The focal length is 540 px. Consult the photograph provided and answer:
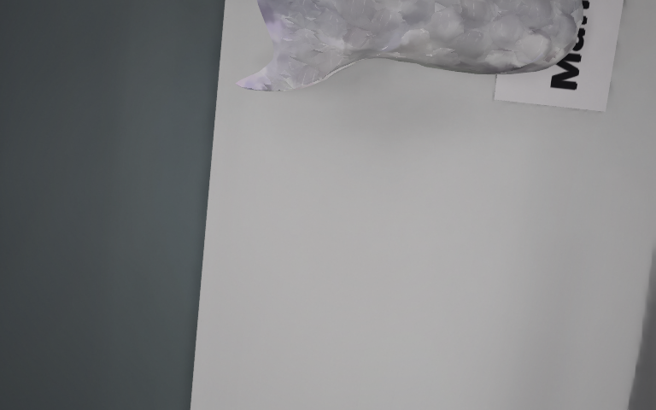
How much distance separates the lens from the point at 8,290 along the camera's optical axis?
3.597 feet

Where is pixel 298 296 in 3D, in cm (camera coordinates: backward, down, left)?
(-20.8, 3.6, 1.1)

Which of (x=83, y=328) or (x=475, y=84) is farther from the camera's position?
(x=83, y=328)

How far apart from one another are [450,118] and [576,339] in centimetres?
9.4

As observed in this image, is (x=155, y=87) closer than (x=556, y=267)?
No

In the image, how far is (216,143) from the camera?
0.204 metres

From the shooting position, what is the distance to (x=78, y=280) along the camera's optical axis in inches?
42.27

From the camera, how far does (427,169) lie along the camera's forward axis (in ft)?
0.641

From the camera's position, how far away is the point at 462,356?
203mm

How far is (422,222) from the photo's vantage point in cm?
19.8

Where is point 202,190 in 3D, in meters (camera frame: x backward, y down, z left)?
(-1.016, -0.027, 0.238)

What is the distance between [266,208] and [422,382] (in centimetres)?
9.0

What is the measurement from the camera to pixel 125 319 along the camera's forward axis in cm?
107.2

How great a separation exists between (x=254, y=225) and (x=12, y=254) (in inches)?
42.27

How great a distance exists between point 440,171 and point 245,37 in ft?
0.285

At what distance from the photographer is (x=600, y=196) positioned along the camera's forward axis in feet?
0.621

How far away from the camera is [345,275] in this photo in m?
0.204

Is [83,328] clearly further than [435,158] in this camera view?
Yes

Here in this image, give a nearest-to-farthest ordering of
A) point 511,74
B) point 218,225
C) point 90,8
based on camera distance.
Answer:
point 511,74
point 218,225
point 90,8

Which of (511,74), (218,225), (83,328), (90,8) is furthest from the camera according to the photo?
(83,328)

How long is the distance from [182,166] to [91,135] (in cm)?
18.9

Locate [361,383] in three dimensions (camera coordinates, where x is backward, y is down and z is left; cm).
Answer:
(-20.9, 7.0, -1.3)

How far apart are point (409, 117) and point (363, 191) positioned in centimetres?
3.2
